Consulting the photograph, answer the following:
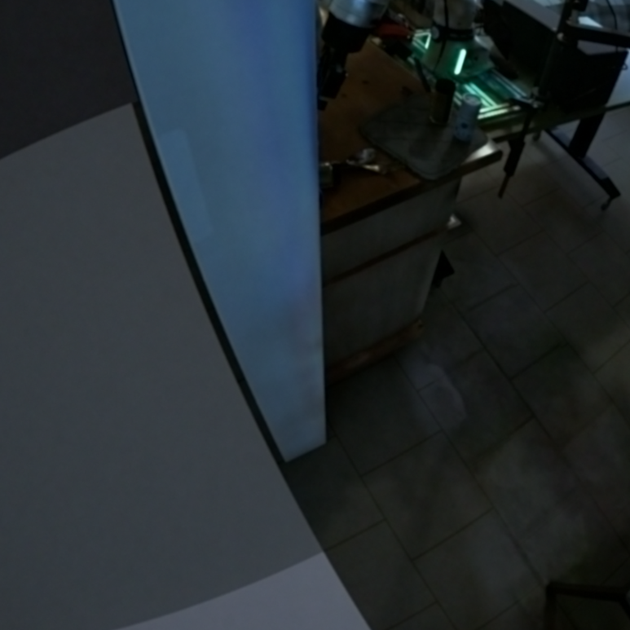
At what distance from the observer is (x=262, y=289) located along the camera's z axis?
55.4 centimetres

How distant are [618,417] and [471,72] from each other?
4.319 feet

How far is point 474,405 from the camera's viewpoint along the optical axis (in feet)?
4.792

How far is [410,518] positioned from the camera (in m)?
1.289

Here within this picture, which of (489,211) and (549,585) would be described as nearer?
(549,585)

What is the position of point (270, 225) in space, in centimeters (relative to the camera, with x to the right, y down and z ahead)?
(-4.7, -9.4, 46.4)

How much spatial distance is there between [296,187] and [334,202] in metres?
0.334

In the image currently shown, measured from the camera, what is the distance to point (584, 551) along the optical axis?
1.171m

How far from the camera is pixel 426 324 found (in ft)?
5.322

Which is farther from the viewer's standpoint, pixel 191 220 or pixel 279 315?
pixel 279 315

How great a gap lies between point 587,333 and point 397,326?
81.6 centimetres

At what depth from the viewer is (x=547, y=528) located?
4.031 feet

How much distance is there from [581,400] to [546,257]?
0.653 m

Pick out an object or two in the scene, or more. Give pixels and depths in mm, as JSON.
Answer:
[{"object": "grey cloth", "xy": [397, 129], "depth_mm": 841}]

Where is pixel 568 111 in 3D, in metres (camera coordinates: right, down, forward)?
(0.743, -0.574, 1.067)

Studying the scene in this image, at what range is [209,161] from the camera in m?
0.359

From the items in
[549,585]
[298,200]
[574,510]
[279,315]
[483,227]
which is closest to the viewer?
[298,200]

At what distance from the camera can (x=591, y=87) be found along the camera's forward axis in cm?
101.1
